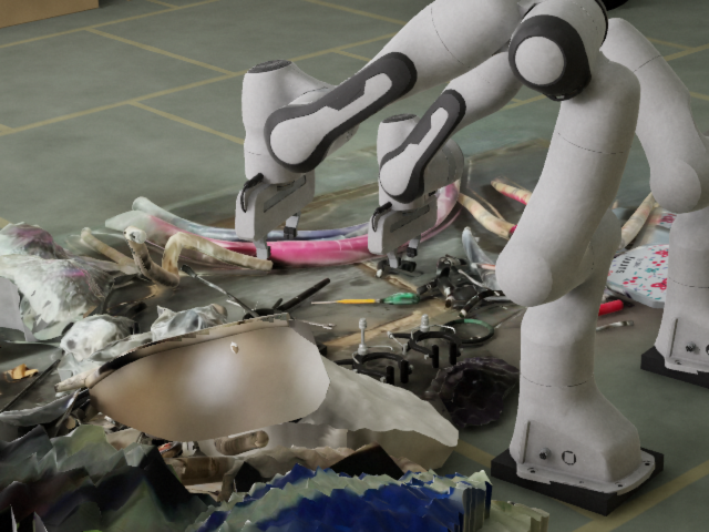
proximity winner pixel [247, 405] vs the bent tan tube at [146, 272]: Pixel [247, 405].
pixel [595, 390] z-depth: 2.52 metres.
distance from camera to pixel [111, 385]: 2.31 metres.
